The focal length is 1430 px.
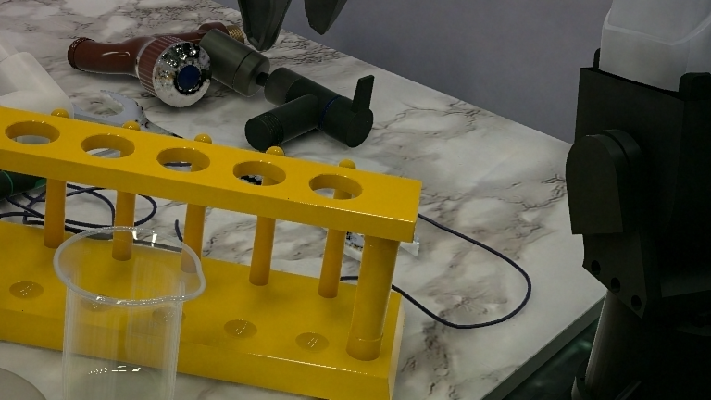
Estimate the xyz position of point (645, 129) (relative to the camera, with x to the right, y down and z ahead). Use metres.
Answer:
(0.107, -0.026, 0.529)

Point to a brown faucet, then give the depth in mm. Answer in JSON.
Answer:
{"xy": [183, 65], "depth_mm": 831}

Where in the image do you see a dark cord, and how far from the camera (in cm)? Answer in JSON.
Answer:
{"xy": [529, 284], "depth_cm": 72.0}

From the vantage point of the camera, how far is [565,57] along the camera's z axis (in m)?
0.921

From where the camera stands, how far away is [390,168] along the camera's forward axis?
0.821 m

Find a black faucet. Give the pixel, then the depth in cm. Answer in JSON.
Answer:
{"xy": [295, 92], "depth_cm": 84.5}

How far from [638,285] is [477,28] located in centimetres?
44.7

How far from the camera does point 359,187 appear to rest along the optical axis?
59.4 centimetres

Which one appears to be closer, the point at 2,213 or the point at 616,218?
the point at 616,218

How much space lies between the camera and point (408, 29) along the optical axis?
0.983 m

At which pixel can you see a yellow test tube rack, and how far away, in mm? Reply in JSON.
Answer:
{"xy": [282, 319], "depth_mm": 637}

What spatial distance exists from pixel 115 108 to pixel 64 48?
3.81 inches

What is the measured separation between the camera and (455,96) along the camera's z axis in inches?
38.51

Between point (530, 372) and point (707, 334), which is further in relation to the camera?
point (530, 372)

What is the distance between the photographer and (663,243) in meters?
0.532

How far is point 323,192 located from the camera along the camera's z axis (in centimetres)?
78.4

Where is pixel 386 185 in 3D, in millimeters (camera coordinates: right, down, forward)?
(13, -6, 596)

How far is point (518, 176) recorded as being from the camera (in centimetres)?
83.7

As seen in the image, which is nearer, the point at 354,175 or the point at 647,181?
the point at 647,181

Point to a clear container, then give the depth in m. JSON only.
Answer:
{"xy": [127, 321], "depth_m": 0.548}

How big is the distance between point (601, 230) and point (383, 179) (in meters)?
0.106
